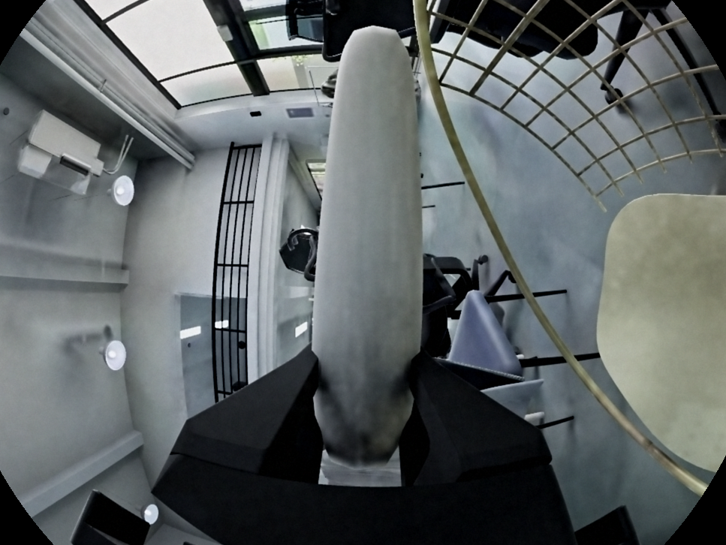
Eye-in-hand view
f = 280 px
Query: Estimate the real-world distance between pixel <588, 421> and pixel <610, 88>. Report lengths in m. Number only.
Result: 0.984
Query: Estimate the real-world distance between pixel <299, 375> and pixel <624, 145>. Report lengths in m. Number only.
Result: 0.374
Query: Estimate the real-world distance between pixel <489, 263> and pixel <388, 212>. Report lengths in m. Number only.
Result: 1.692
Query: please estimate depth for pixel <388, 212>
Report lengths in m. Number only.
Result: 0.081
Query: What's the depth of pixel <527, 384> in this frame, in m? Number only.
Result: 0.499
